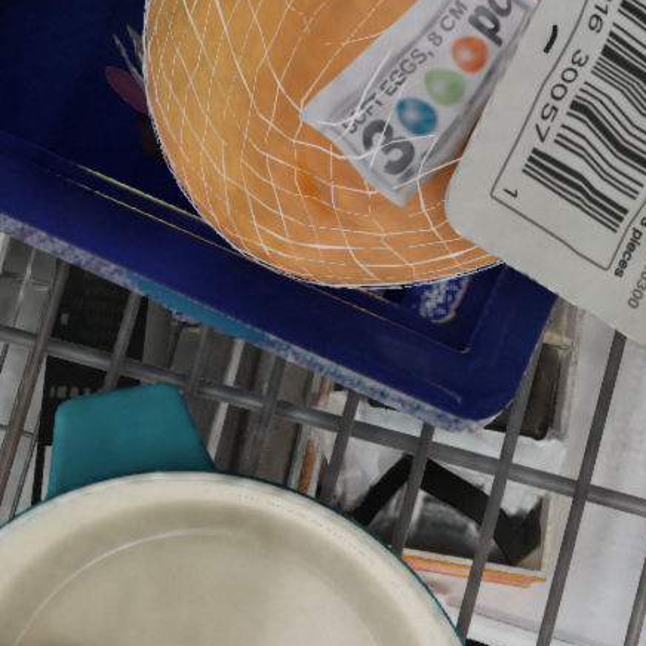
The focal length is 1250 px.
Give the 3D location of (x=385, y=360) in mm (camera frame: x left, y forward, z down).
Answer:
(-9, 177, 5)

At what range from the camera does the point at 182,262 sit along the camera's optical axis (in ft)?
0.585

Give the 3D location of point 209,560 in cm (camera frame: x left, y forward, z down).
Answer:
(2.8, 30.2, 5.8)

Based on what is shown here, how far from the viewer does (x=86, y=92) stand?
1.041 feet

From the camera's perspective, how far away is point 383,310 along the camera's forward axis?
18.5 centimetres

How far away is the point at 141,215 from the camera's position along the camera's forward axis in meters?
0.180

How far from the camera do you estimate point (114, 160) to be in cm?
31.5

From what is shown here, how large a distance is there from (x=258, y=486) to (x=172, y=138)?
9.8 cm

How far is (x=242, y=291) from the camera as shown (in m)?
0.178

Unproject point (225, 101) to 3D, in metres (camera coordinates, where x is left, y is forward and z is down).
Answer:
(0.012, 0.156, -0.027)

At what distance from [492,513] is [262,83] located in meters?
0.183

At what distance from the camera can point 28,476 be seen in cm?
103.2

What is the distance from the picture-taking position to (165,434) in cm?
25.6

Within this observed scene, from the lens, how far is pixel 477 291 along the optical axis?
18.6 cm
